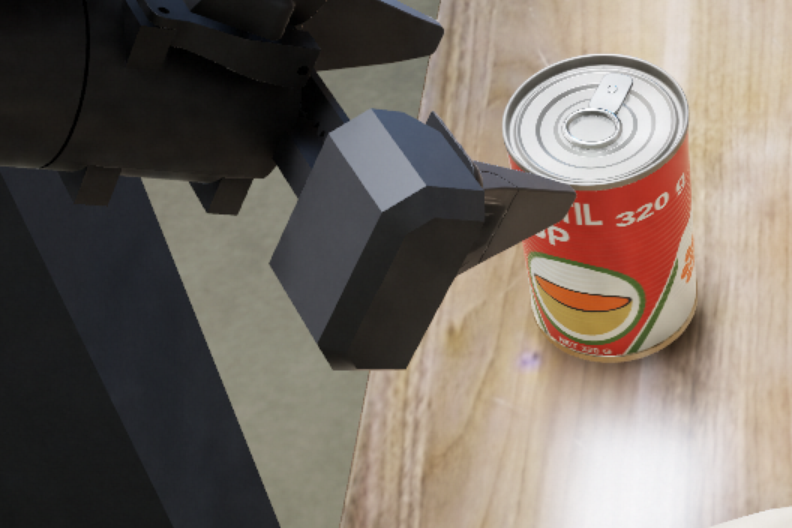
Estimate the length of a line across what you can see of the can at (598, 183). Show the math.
Real span ≈ 12.0 cm
Opposite edges: (593, 54), (606, 362)
Span in the image = √((606 − 593)² + (362 − 54)²) = 308 px
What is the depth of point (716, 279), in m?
0.706
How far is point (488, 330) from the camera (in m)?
0.709
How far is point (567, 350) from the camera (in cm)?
69.3
